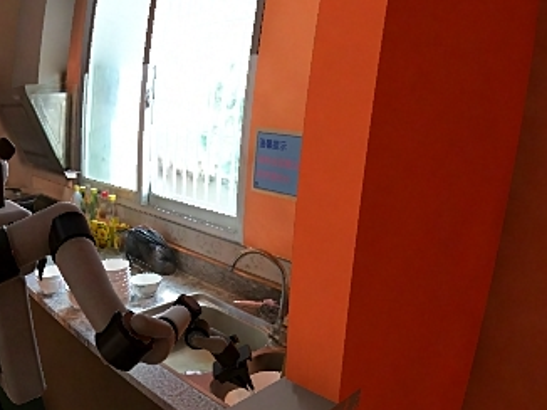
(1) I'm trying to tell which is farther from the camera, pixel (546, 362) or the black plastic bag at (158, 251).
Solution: The black plastic bag at (158, 251)
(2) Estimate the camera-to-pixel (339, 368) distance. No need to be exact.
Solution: Approx. 61 centimeters
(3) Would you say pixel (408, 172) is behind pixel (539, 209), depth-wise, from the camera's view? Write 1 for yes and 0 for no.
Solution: 0
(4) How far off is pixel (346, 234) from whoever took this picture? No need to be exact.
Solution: Approx. 58 centimeters
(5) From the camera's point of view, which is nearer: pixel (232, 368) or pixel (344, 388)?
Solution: Pixel (344, 388)
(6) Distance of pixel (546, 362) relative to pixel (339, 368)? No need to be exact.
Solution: Approx. 71 centimeters
